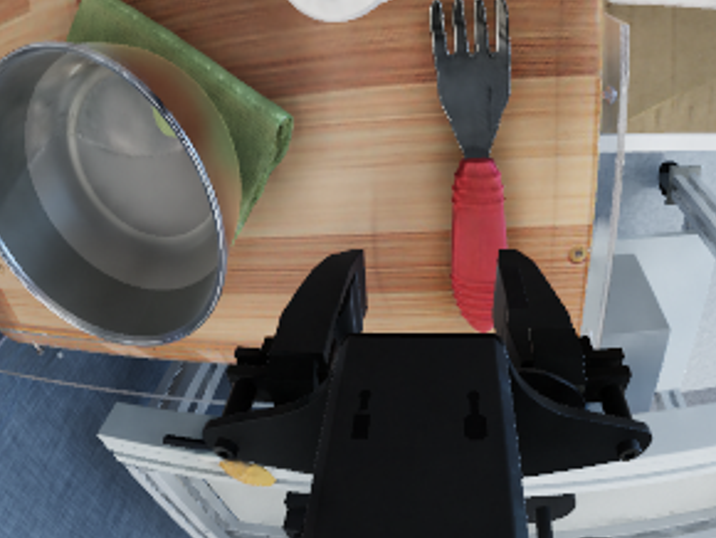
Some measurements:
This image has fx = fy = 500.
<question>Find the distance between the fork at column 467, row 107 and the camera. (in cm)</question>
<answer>Somewhere near 16.0 centimeters.</answer>
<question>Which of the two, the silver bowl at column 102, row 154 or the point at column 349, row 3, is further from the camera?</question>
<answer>The silver bowl at column 102, row 154.</answer>
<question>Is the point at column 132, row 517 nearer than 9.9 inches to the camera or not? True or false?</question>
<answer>False.</answer>
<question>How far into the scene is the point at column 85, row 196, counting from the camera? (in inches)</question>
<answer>That's 8.3 inches.</answer>
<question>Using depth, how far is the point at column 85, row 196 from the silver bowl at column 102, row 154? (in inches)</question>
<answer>Somewhere around 1.0 inches.</answer>
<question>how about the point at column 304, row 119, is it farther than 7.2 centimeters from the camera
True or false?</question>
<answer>True.</answer>
